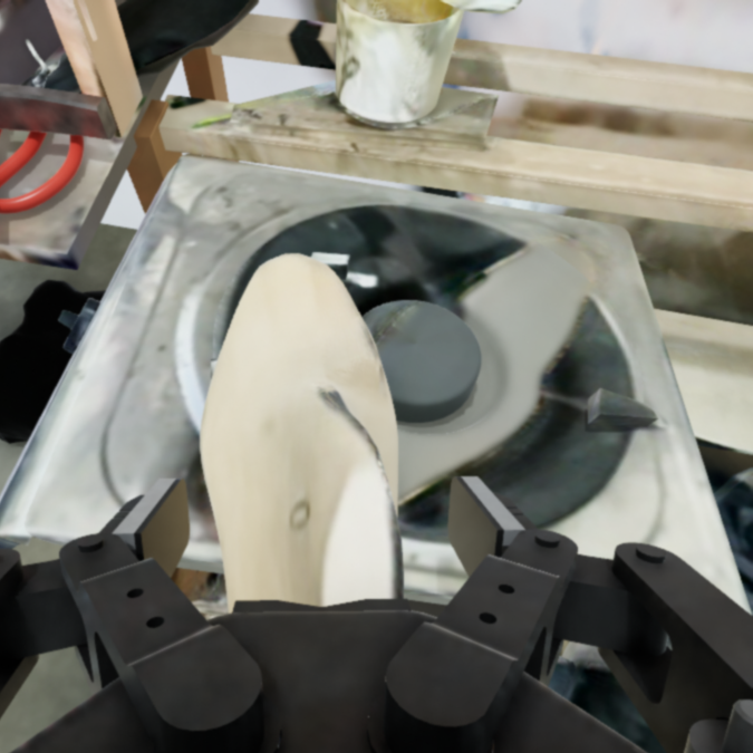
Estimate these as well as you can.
### How far in front of the tool tip does pixel column 461, row 421 sit along the gripper's axis, ignoring sideways offset?
approx. 5.0 inches

### left or right to line up w/ pixel column 100, row 489?
left

### Does pointing the jaws straight at pixel column 611, row 181 require an upward or a downward shift in the gripper camera image?
up

### Where's pixel column 461, row 421 relative to the claw, left or right?
right

### How far forward along the approach axis does pixel column 100, row 489 sit relative to the gripper's fingertips?
approx. 2.1 inches

### How much left-right adjustment before the fingers are lined up with pixel column 611, row 181?
right 8.3 inches

### How far ahead of the fingertips is pixel column 611, row 181, measured along the gripper's pointing direction?
approx. 9.1 inches

